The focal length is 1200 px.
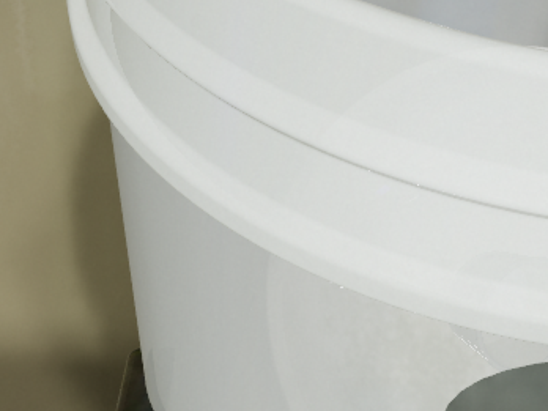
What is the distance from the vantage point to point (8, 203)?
248 millimetres

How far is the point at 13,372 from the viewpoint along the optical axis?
239 mm

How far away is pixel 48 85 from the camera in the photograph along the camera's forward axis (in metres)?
0.26

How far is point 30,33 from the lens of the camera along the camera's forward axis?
259 millimetres

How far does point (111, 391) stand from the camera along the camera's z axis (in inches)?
9.47

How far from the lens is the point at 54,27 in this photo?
0.854ft

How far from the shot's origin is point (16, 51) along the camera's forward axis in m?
0.26

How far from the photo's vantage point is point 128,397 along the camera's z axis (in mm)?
141
